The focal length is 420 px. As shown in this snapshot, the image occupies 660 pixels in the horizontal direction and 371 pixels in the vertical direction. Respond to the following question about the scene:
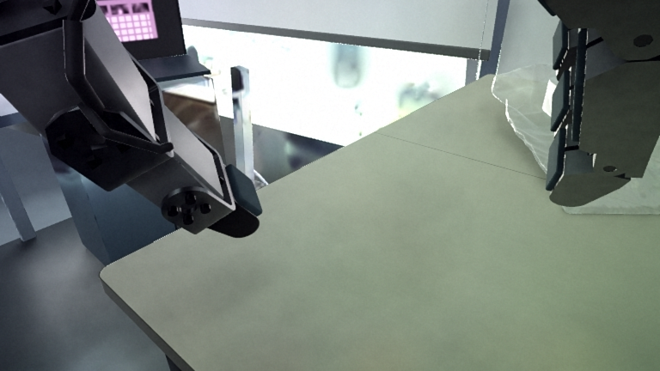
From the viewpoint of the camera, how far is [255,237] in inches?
15.05

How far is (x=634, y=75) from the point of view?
0.360 ft

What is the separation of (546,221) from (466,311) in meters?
0.154

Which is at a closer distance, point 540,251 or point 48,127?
point 48,127

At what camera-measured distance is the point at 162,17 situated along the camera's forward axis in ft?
4.181

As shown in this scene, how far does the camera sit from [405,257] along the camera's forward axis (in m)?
0.353

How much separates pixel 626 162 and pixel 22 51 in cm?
17.8

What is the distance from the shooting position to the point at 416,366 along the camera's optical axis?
0.854 feet

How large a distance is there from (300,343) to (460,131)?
41.8 centimetres

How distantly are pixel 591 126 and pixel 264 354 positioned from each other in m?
0.227

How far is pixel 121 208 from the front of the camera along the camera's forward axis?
1.419 metres

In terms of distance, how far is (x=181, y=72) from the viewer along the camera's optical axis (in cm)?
112.4

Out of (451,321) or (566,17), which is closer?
(566,17)

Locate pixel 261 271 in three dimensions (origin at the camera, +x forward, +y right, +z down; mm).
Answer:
(341, -56, 71)

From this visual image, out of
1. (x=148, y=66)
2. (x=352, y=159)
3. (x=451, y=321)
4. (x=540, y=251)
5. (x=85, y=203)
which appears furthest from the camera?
(x=85, y=203)

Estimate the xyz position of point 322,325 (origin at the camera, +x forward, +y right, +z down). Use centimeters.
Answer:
(29.1, -0.5, 9.8)

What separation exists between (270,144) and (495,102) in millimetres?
1164

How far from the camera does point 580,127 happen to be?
0.136 m

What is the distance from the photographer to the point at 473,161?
1.669 feet

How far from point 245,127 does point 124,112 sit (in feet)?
4.330

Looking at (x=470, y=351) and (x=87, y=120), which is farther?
(x=470, y=351)

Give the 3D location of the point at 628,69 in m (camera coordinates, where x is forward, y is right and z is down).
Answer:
(0.109, 0.078, -0.030)

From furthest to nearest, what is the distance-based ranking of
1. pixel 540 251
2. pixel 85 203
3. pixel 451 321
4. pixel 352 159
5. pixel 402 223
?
pixel 85 203 → pixel 352 159 → pixel 402 223 → pixel 540 251 → pixel 451 321
